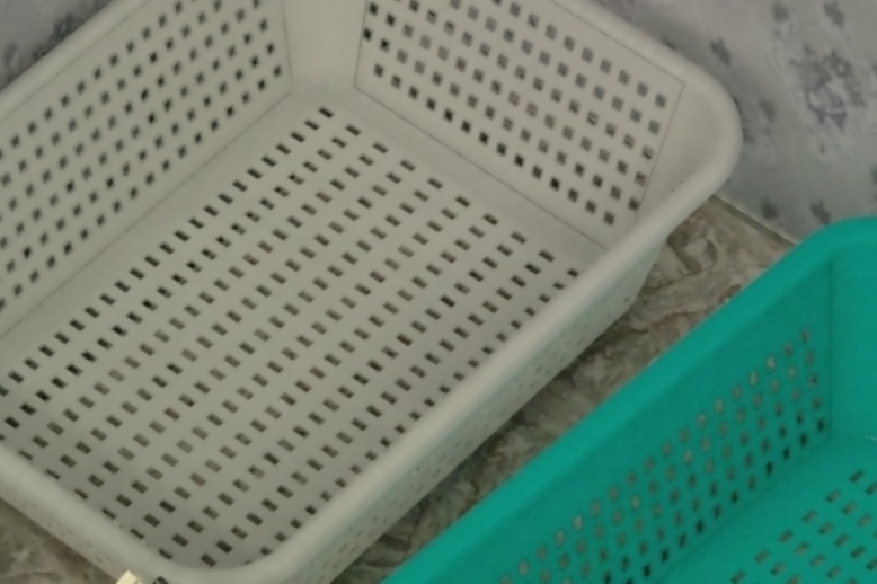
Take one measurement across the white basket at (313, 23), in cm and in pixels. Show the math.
Real size ≈ 25.3 cm
Edge pixels: (91, 18), (481, 443)
Size in pixels = √((481 − 91)² + (443 − 18)²) = 577 px
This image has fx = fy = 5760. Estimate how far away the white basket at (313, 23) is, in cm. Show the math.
Depth = focal length × real size ÷ size in pixels = 5760 × 25.3 ÷ 577 = 252.6 cm
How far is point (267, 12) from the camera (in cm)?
256.2
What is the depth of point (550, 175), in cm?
253.6
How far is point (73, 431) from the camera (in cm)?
246.6
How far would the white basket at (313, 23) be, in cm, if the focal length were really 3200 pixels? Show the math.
Depth = focal length × real size ÷ size in pixels = 3200 × 25.3 ÷ 577 = 140.3 cm
